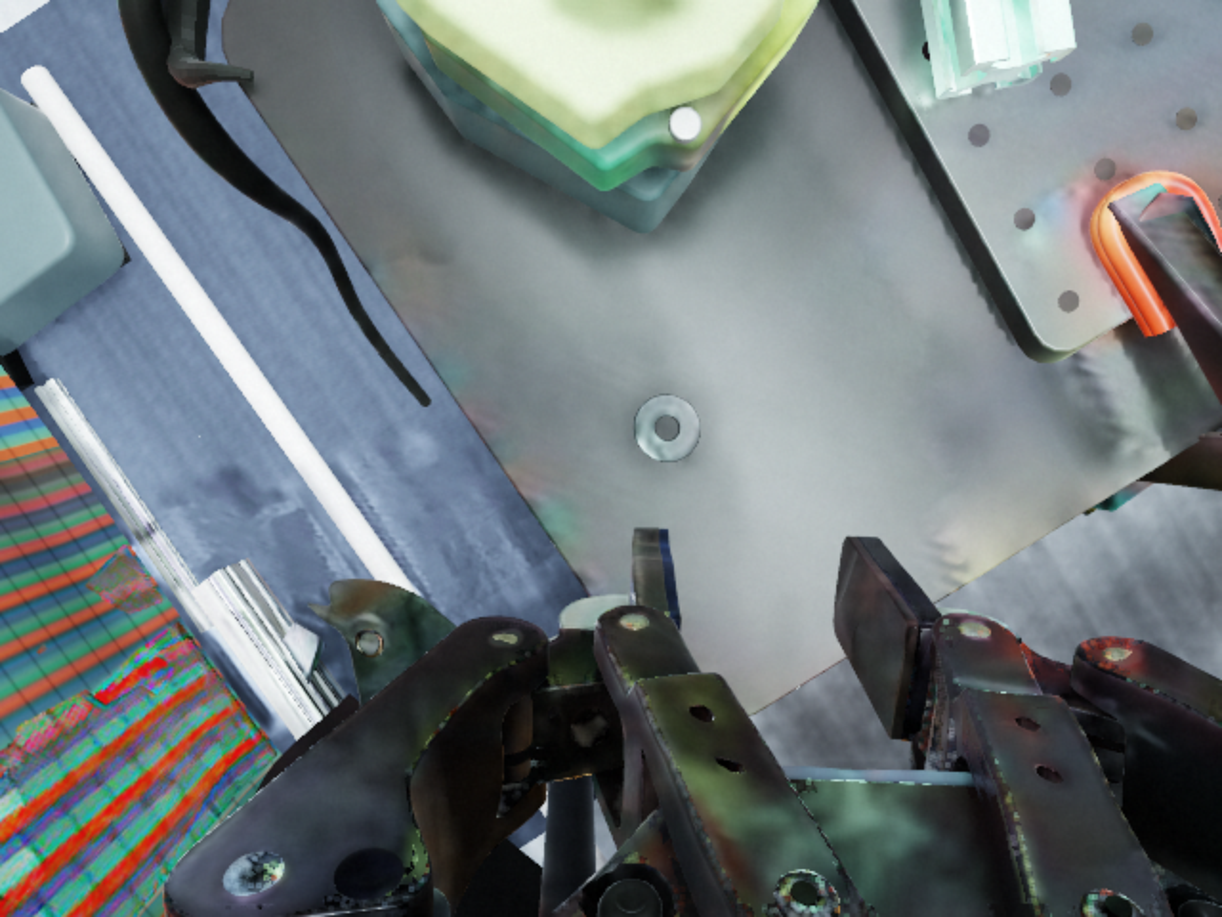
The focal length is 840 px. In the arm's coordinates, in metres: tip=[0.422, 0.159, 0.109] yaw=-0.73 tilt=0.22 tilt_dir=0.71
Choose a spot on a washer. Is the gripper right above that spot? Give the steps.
Washer: pixel (667, 451)
Spot straight below the gripper: (697, 521)
Offset right in the image ≈ -0.010 m
Offset up in the image ≈ 0.020 m
Image right, in the arm's axes = (cos(yaw), sin(yaw)) = (cos(-0.73), sin(-0.73)) = (0.745, -0.667)
Image up, in the arm's axes = (-sin(yaw), cos(yaw)) = (0.667, 0.745)
Move = offset right · image right + offset up · image up = -0.010 · (0.745, -0.667) + 0.020 · (0.667, 0.745) = (0.006, 0.022) m
Target = tip + move = (0.422, 0.159) + (0.006, 0.022) = (0.428, 0.181) m
Length of the move = √(0.006² + 0.022²) = 0.023 m
Lined up (within 0.02 m)? 0.023 ≥ 0.02, so no
